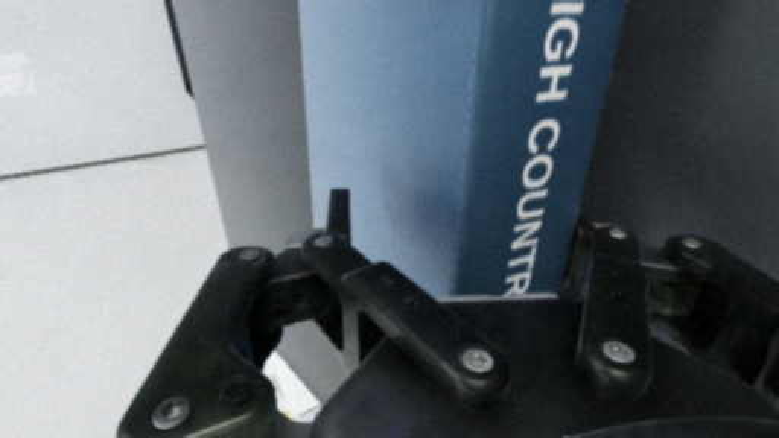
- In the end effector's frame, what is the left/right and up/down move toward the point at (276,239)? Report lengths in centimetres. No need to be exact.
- left: 14 centimeters, down: 21 centimeters
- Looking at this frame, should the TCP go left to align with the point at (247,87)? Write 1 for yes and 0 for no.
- 1
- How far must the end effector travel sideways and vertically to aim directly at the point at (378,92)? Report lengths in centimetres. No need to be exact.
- left: 2 centimeters, up: 4 centimeters
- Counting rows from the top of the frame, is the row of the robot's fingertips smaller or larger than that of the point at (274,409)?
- smaller
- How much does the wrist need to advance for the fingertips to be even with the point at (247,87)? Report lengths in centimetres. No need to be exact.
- about 38 centimeters
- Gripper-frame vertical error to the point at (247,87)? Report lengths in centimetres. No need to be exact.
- down: 2 centimeters
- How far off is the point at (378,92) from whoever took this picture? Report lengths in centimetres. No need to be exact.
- about 16 centimeters
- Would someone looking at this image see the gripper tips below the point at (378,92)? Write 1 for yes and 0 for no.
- 1
